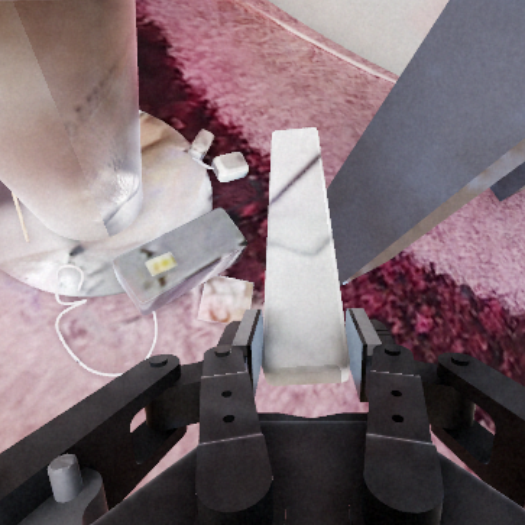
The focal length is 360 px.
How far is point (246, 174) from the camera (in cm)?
73.0
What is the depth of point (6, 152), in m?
0.36
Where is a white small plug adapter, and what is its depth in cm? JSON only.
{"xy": [227, 164], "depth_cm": 70.4}
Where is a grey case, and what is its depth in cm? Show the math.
Location: (190, 246)
Opposite edges: (124, 290), (235, 225)
Span in the image = sqrt((235 - 124)^2 + (290 - 225)^2) = 129 px
True span ≈ 20.0 cm
Depth = focal length * true span / span in the image = 360 * 20.0 / 129 = 55.8 cm
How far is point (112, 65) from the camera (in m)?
0.33
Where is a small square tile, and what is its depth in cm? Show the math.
Location: (227, 304)
Opposite edges: (202, 296), (250, 306)
Span in the image = sqrt((250 - 202)^2 + (306 - 296)^2) = 49 px
True span ≈ 8.3 cm
Depth = focal length * true span / span in the image = 360 * 8.3 / 49 = 61.0 cm
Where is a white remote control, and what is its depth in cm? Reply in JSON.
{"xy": [292, 237], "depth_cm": 19.7}
